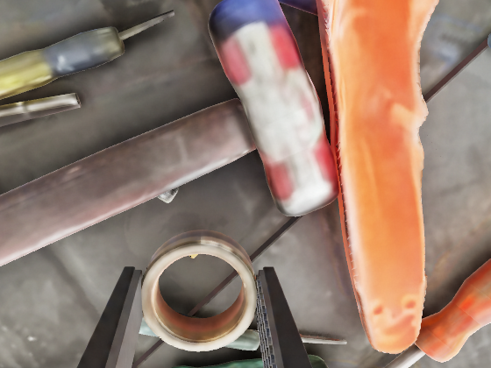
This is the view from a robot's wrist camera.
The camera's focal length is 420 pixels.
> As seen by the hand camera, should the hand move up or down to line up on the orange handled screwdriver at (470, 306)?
down
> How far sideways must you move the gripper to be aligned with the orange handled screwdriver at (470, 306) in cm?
right: 13.4
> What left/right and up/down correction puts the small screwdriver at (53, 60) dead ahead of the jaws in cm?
left: 6.4 / up: 8.9
